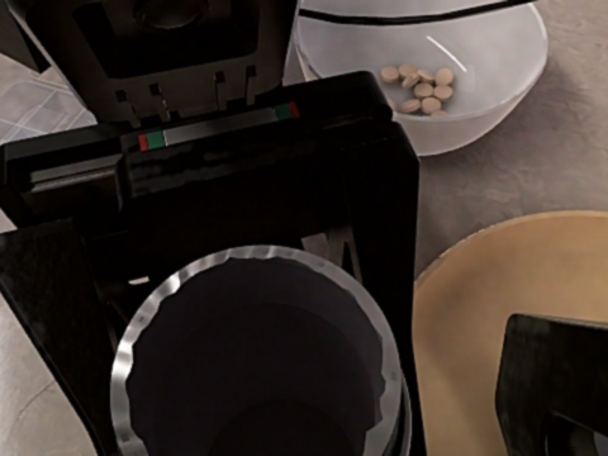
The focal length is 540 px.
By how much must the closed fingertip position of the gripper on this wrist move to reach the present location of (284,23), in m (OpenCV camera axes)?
(0.007, -0.048, 0.006)

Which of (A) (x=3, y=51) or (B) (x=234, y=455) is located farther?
(A) (x=3, y=51)

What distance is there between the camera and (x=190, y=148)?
0.13m

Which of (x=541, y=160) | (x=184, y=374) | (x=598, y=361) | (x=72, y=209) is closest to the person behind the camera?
(x=598, y=361)

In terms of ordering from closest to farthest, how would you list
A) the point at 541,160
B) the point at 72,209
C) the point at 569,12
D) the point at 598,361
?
the point at 598,361, the point at 72,209, the point at 541,160, the point at 569,12

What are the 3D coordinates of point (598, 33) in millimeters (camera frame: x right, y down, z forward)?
(200, -132, 369)

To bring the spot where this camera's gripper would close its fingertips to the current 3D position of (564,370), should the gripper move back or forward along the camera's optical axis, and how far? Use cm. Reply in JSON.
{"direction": "back", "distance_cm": 1.8}

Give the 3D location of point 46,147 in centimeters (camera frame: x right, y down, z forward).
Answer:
(-6.2, -1.9, 13.2)

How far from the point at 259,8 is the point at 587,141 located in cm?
29.4

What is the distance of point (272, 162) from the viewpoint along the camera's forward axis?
0.13 meters

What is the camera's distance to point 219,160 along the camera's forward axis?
0.13 meters

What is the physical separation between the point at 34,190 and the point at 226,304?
65 mm

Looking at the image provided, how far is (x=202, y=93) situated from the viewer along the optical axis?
0.10 meters

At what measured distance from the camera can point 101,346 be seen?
11.5cm

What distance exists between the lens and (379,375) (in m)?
0.09

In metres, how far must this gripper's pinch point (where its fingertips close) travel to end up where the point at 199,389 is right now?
0.06

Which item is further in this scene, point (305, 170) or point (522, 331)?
point (305, 170)

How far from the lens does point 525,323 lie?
67 mm

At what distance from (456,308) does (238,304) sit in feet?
0.56

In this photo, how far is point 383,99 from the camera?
0.467 feet

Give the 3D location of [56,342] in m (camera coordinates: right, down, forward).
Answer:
(-0.052, 0.024, 0.114)

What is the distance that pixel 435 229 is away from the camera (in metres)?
0.28

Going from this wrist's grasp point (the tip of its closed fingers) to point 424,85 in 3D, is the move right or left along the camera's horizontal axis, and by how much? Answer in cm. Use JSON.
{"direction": "right", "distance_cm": 8.2}

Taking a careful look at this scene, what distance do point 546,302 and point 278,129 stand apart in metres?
0.18

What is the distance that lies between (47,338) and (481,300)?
0.19 meters

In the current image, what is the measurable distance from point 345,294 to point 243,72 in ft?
0.14
